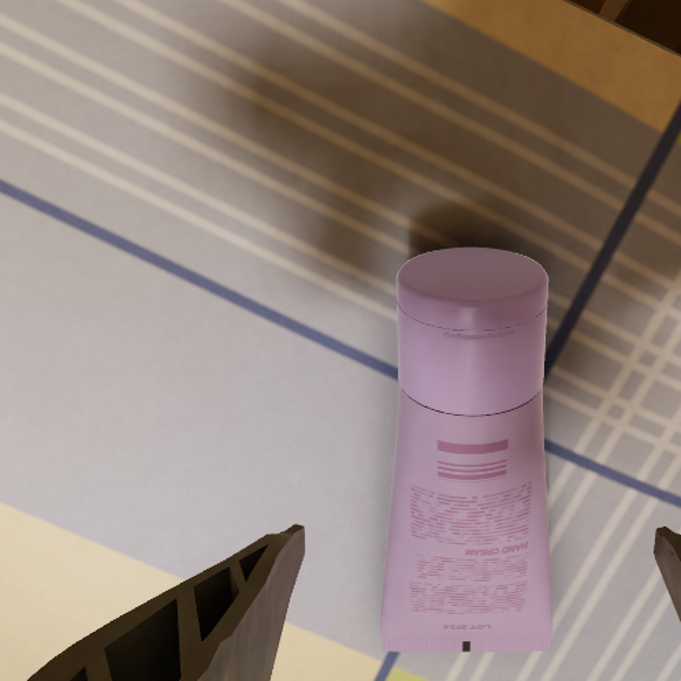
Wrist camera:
<question>from the fingertips, is pixel (490,680) under 30 centimetres away</question>
<answer>Yes</answer>
<question>from the fingertips, is pixel (168,28) under 6 centimetres away</question>
<answer>No</answer>
<question>from the fingertips, is the purple cream tube located at (498,533) under 7 centimetres away</question>
<answer>Yes</answer>
